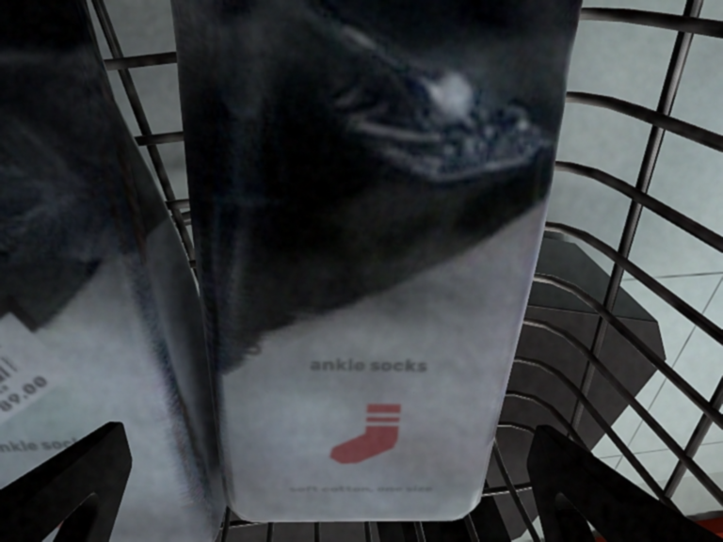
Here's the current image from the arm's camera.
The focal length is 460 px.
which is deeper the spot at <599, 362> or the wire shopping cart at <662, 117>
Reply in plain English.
In terms of distance to the camera, between the spot at <599, 362> and the wire shopping cart at <662, 117> the larger belongs to the spot at <599, 362>.
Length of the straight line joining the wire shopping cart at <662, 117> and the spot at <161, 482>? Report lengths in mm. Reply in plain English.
From the wire shopping cart at <662, 117> to the spot at <161, 482> it is 185 millimeters.
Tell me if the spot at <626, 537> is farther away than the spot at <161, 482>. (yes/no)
no
